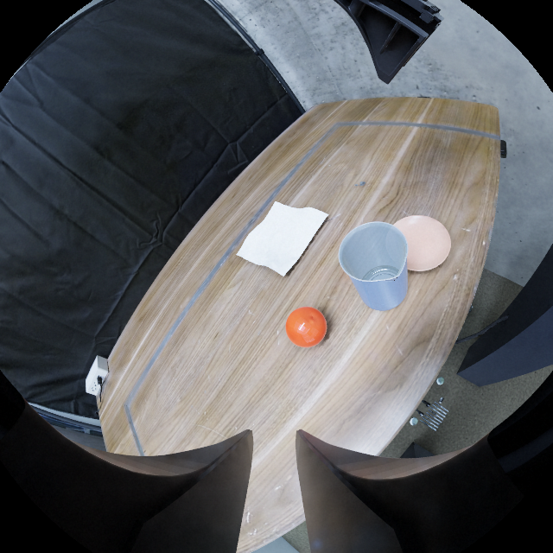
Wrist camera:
Question: Which is further off, the white napkin at pixel (281,253) or the white power strip box at pixel (94,372)?
Answer: Between the white napkin at pixel (281,253) and the white power strip box at pixel (94,372), the greater distance from the camera belongs to the white power strip box.

Question: The translucent blue measuring cup at pixel (366,262) or the surface at (46,244): which one is nearer the camera?
Answer: Of the translucent blue measuring cup at pixel (366,262) and the surface at (46,244), the lower depth value goes to the translucent blue measuring cup at pixel (366,262).

Question: Depth to the orange-red ball at pixel (308,321), please.
Answer: By my estimate, the orange-red ball at pixel (308,321) is 270 mm from the camera.

Question: Depth-wise, the surface at (85,135) or the surface at (229,57): which comes first?
Answer: Looking at the surface at (85,135) and the surface at (229,57), what sits nearer the lens is the surface at (85,135).

Question: Tell me: the surface at (390,213) or the surface at (162,173), which is nearer the camera?
Answer: Between the surface at (390,213) and the surface at (162,173), the lens is nearest to the surface at (390,213).

